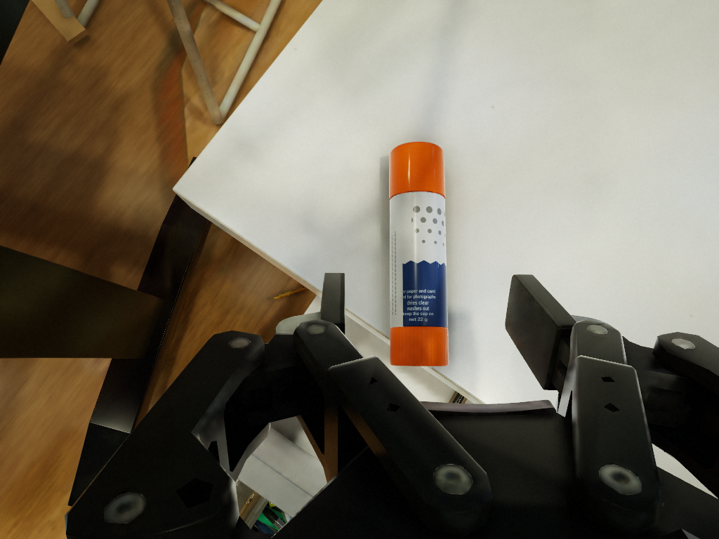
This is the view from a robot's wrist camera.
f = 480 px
Depth of the point at (625, 538) from the viewer? (in millimetres)
Answer:
Around 71 millimeters.
Let me know whether the point at (415, 486) is farther from the camera than 180 millimeters. Write 1 for yes and 0 for no.
Answer:
0
How far is the point at (462, 144) away from the point at (662, 140)? (in millimetres)
Answer:
My estimate is 108 millimeters.
